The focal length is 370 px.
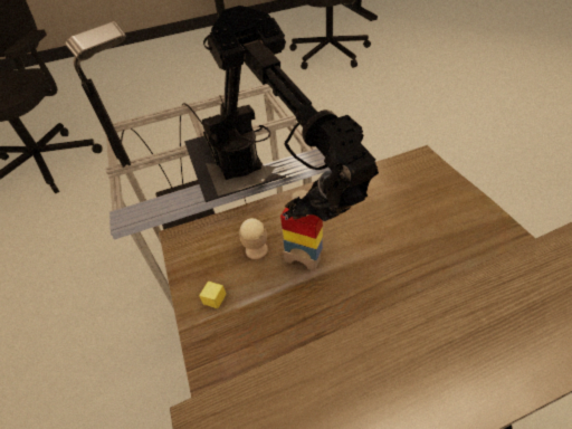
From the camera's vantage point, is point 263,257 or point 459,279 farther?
point 263,257

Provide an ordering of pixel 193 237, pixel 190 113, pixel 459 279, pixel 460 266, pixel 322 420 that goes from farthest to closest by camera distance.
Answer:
1. pixel 190 113
2. pixel 193 237
3. pixel 460 266
4. pixel 459 279
5. pixel 322 420

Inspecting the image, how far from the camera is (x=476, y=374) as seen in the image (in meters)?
0.394

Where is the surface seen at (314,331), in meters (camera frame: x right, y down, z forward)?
(0.044, 0.182, 0.583)

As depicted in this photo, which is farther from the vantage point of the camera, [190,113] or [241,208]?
[190,113]

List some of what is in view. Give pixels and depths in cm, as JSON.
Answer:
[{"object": "yellow cube", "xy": [209, 298], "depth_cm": 60.8}, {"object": "yellow block", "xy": [313, 244], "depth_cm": 61.2}, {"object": "wooden egg cup", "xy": [255, 249], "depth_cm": 68.8}, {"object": "light wooden block", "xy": [302, 257], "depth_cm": 64.9}]

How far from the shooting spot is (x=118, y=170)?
918mm

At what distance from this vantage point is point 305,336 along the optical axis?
22.77 inches

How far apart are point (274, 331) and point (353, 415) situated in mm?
229

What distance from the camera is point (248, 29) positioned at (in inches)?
20.71

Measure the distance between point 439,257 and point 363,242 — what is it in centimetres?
13.3

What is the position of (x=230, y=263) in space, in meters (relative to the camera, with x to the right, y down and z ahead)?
(-0.102, 0.089, 0.690)

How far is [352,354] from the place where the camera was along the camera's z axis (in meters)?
0.420

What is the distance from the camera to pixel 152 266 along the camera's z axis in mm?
1055

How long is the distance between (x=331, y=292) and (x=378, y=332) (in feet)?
0.645

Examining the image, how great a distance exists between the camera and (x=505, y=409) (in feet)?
1.212

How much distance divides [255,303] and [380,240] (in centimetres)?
25.8

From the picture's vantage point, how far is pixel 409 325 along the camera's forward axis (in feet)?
1.438
